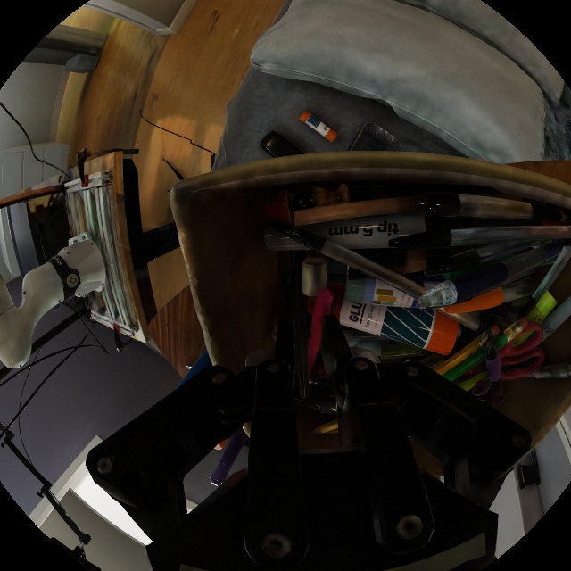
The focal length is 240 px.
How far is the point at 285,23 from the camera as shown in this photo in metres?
0.289

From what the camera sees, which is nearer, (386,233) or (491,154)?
(386,233)

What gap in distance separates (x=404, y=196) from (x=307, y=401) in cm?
17.4

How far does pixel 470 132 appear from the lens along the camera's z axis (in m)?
0.302

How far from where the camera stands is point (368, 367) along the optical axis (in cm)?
7.8

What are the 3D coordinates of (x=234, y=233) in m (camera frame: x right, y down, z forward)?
(-0.026, -0.026, 0.117)

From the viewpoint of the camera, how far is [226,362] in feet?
0.381

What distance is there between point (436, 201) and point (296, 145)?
22.69 inches

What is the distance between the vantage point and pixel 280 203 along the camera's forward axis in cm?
10.8

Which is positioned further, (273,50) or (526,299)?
(273,50)

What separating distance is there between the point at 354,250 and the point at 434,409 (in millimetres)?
101

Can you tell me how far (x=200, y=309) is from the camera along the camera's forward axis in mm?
96

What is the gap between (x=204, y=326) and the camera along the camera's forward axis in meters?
0.101

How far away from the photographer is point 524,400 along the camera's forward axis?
0.371 ft

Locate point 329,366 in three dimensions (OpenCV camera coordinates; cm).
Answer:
(2.0, 3.6, 10.2)

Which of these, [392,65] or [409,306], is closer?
[409,306]

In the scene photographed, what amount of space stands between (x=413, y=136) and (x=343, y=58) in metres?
0.290
